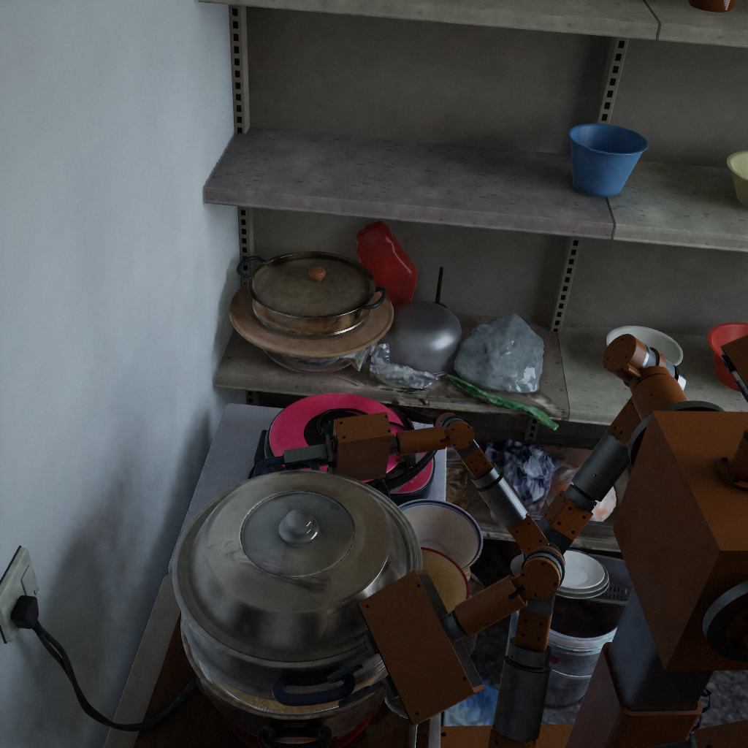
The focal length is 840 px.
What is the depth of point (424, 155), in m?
2.039
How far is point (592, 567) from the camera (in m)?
2.254
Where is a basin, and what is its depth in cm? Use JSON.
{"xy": [592, 168], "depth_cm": 185.3}
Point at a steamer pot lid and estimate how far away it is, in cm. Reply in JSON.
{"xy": [251, 556], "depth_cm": 113.7}
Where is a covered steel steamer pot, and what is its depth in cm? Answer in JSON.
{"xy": [279, 679], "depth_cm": 107.6}
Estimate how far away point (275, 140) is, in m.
2.061
